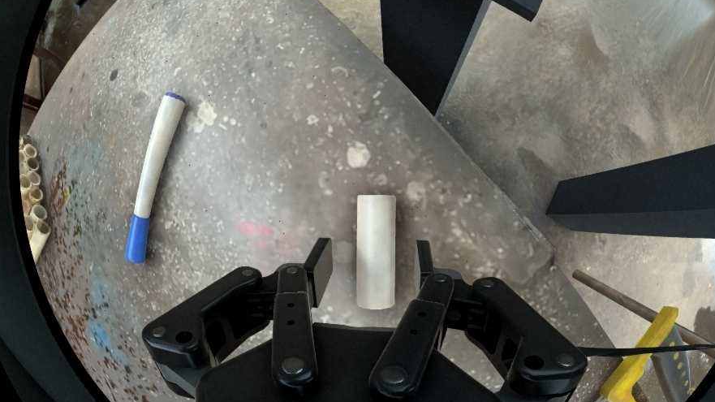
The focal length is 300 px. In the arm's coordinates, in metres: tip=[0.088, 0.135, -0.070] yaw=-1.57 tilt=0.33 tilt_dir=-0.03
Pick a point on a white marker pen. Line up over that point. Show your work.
White marker pen: pixel (142, 207)
Where the gripper would land: (375, 250)
Gap right in the picture ≈ -0.176 m
Gap up in the picture ≈ 0.015 m
Picture right, in the arm's axes = (cos(yaw), sin(yaw)) = (cos(-1.57), sin(-1.57)) = (0.001, -1.000)
Picture up, in the arm's axes = (-sin(yaw), cos(yaw)) = (1.000, 0.001)
Move = gap right × picture right + gap up × picture up = -0.176 × (0.001, -1.000) + 0.015 × (1.000, 0.001) = (0.015, 0.176) m
Target = tip + move = (0.088, 0.135) + (0.015, 0.176) = (0.103, 0.311) m
Distance to move = √(0.015² + 0.176²) = 0.177 m
Lined up before the move (within 0.02 m)? 0.177 ≥ 0.02, so no
